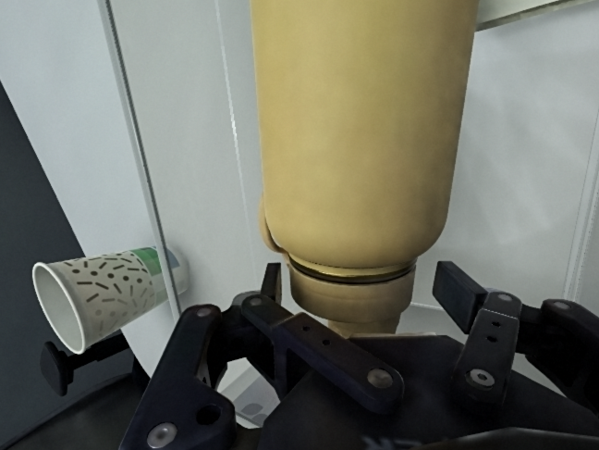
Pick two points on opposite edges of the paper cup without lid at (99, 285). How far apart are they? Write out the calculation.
Physical span ≈ 7.3 cm
Edges: (92, 256), (111, 333)
Span in the image = sqrt((111 - 92)^2 + (333 - 256)^2) = 79 px
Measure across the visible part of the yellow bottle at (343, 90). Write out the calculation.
Physical span ≈ 7.9 cm
Edges: (256, 90), (465, 90)
Span in the image = 465 - 256 = 209 px
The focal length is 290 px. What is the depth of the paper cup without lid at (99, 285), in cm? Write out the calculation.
Distance from the camera = focal length * physical span / span in the image = 290 * 7.3 / 79 = 26.8 cm
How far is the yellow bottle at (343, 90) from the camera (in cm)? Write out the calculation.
Distance from the camera = focal length * physical span / span in the image = 290 * 7.9 / 209 = 11.0 cm
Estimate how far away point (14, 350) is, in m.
1.081
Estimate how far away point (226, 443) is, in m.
0.066
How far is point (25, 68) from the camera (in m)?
0.400
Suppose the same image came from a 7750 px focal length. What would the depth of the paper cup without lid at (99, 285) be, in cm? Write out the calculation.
Distance from the camera = focal length * physical span / span in the image = 7750 * 7.3 / 79 = 716.1 cm
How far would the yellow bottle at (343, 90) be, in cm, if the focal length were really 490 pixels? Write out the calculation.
Distance from the camera = focal length * physical span / span in the image = 490 * 7.9 / 209 = 18.5 cm
